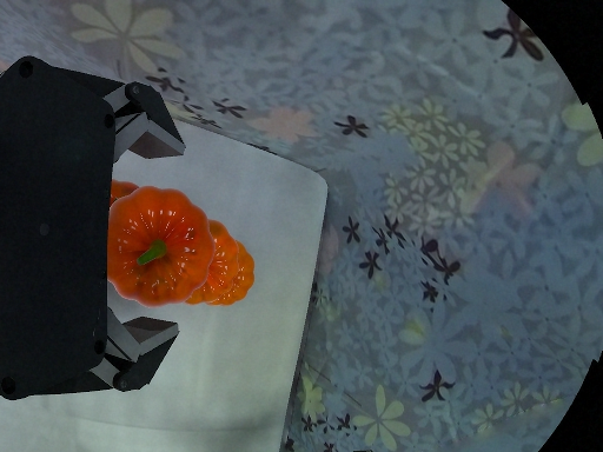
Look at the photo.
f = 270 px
Is the surface at x=181, y=333 inside 11 cm of the manipulator's finger tips? Reply YES or NO. -> NO
I want to know the distance between the gripper fingertips and the surface at x=245, y=220. No need to be exact. Use a full sentence. -> From the fingertips, the distance to the surface at x=245, y=220 comes to 22 cm.
up or down in the picture so the gripper points at the surface at x=253, y=228
Use a full sentence. -> The gripper, to aim squarely at the surface at x=253, y=228, must move in the image up.
Project the fingertip-to-surface at x=253, y=228 vector onto the approach axis: how long is it? No need to be exact. Use a full sentence. -> Only counting the approach direction, the surface at x=253, y=228 is forward of the fingertip plane by 22 cm.
